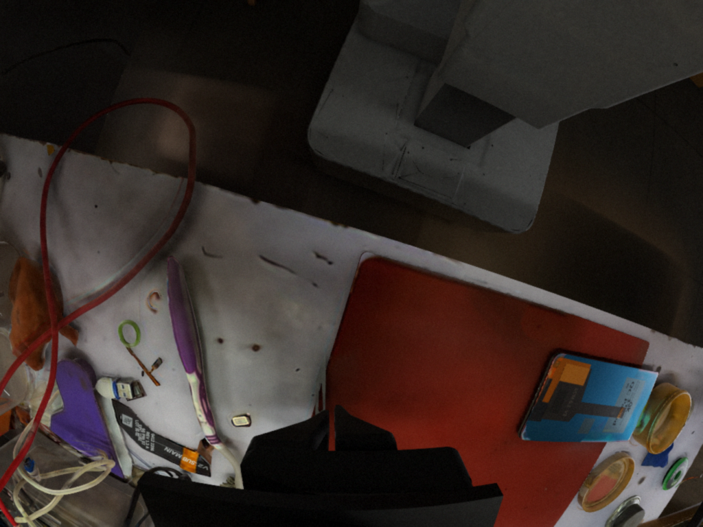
the round yellow lid at (621, 471) L/R of the gripper: Right
the blue phone component left-right relation to gripper: Right
wrist image vertical delta from the gripper's centerline to the blue phone component: 0.025 meters down
the spot at (488, 92) left or right of hand: Right
